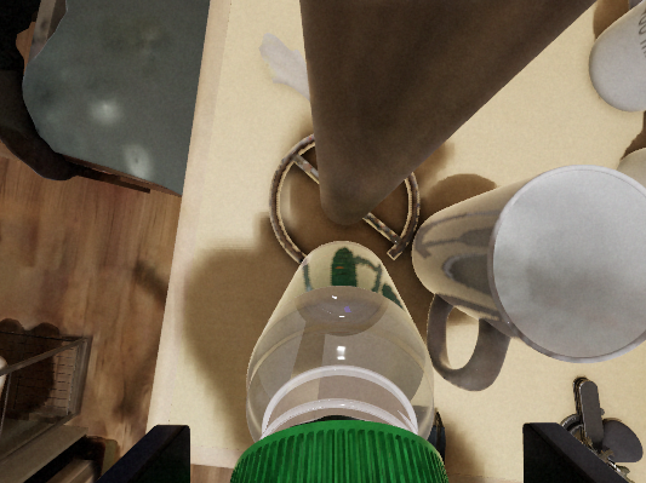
tool-frame move to the white mug seen at (583, 237): right 14.1 centimetres, up 5.4 centimetres, forward 8.4 centimetres
end effector lateral offset to the round metal holder seen at (308, 167): left 3.3 centimetres
tip-to-pixel (223, 130) offset: left 11.1 centimetres, up 15.4 centimetres, forward 15.8 centimetres
remaining TCP advance to the round metal holder seen at (308, 167): 14.9 centimetres
distance, fingertips to pixel (575, 130): 32.2 centimetres
